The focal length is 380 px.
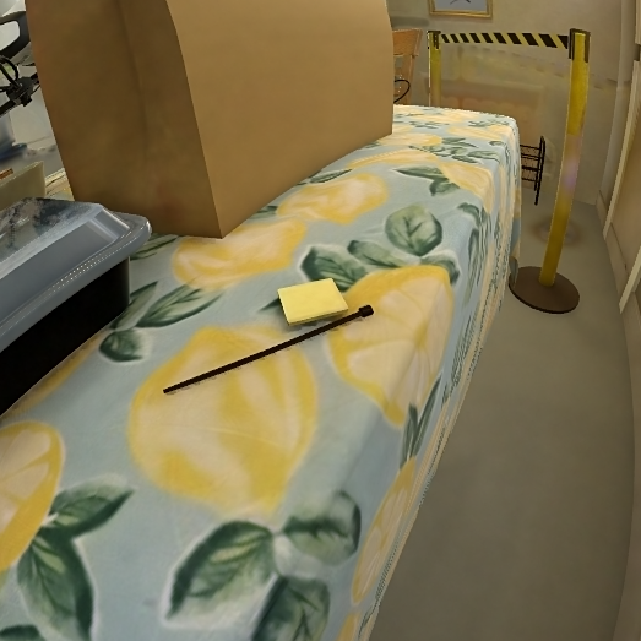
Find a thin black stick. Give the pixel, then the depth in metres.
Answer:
(368, 311), 0.152 metres

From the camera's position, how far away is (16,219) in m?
0.191

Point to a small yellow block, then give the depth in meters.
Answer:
(304, 299), 0.160 meters

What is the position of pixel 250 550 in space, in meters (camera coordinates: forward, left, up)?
(0.085, 0.018, -0.059)

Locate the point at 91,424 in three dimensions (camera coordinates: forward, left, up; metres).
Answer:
(0.123, 0.087, -0.038)

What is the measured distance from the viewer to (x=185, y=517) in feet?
0.306

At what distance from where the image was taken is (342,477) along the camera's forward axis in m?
0.104

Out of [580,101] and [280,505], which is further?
[580,101]

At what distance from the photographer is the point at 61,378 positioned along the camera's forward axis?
0.475ft

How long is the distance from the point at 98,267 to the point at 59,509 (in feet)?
0.306

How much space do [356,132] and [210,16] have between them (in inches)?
8.53

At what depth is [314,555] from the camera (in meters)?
0.093

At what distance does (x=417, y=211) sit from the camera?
231 mm

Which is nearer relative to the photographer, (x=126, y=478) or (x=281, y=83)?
(x=126, y=478)

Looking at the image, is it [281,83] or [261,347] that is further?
[281,83]

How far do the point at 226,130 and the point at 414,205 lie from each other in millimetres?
129

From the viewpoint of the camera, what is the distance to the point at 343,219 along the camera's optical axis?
0.230m

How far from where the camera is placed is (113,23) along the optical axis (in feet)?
0.599

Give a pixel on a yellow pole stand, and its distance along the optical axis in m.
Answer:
(538,281), 1.363 m

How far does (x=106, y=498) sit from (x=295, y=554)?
0.208ft
